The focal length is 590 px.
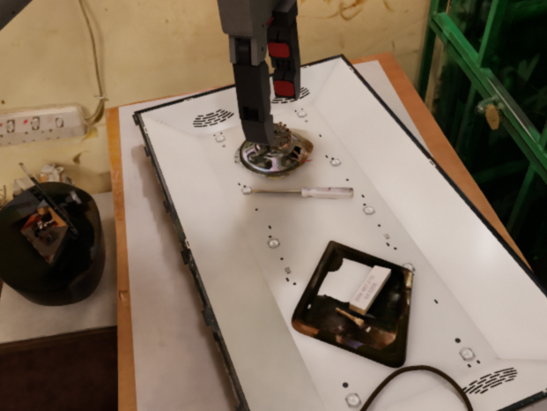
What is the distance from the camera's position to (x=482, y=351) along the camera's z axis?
0.73 meters

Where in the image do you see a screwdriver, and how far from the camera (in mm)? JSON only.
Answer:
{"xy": [333, 191], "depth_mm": 916}

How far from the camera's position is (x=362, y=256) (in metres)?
0.83

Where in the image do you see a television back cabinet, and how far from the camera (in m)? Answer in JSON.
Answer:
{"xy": [207, 311], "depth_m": 0.754}

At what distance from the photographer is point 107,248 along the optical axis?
1367mm

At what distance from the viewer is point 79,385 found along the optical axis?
1.81 meters

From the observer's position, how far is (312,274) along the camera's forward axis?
826 mm

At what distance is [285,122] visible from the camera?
3.503 ft

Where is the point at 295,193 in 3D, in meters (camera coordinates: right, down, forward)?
(0.035, -0.019, 0.939)

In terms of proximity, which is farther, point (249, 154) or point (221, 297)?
point (249, 154)

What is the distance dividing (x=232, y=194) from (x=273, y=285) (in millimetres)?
194

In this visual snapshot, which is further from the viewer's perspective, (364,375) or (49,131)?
(49,131)

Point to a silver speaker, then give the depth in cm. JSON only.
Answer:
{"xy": [258, 161], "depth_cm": 98.9}

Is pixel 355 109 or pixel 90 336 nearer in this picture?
pixel 355 109

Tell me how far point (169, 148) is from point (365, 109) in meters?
0.35

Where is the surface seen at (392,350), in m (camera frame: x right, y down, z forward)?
(0.150, 0.183, 0.738)

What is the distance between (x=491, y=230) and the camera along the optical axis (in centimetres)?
81.7

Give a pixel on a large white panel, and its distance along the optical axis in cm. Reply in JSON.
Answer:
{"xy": [210, 198], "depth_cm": 93.0}

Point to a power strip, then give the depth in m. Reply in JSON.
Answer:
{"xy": [53, 115], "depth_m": 1.293}

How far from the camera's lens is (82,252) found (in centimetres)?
119.1

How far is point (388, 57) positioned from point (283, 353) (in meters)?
0.74

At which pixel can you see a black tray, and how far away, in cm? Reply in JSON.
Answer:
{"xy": [314, 322], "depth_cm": 77.4}

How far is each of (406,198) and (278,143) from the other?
0.741 feet
